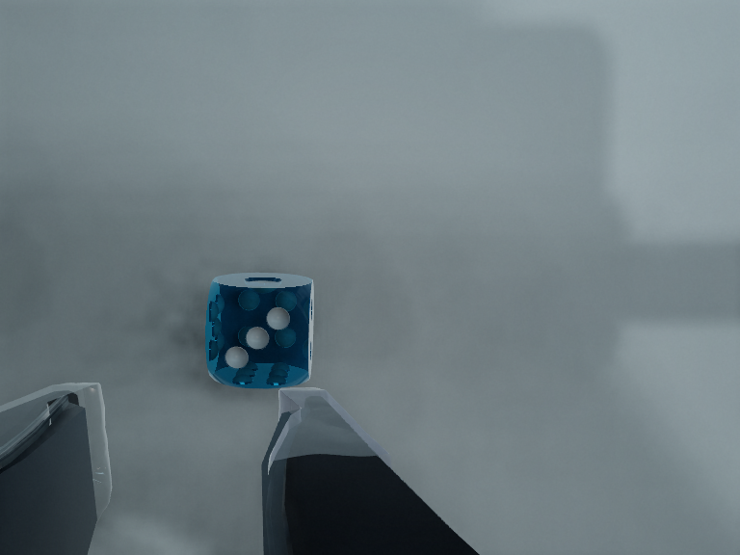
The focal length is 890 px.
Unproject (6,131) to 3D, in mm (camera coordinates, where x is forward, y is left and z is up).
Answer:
(110, 45, 18)

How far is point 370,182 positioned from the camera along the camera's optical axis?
0.367 ft

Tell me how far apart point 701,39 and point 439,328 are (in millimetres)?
48

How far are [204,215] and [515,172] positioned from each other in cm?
3.9

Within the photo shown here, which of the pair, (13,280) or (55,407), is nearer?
(55,407)

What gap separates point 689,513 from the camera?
11.9 centimetres

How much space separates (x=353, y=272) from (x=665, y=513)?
0.05 m

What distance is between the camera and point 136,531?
119 millimetres

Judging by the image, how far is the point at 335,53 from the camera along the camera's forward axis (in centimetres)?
11.0

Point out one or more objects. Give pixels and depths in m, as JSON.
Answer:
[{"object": "blue die", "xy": [239, 341], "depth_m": 0.102}]

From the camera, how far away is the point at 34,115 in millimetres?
110

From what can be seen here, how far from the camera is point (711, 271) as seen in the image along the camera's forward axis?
11.4 cm

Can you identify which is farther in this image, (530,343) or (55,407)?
(530,343)

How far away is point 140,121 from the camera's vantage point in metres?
0.11

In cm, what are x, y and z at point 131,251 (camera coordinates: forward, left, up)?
(11.3, 3.0, 0.3)

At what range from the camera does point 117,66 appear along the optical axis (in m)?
0.11

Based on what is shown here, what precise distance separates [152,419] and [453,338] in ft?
0.13
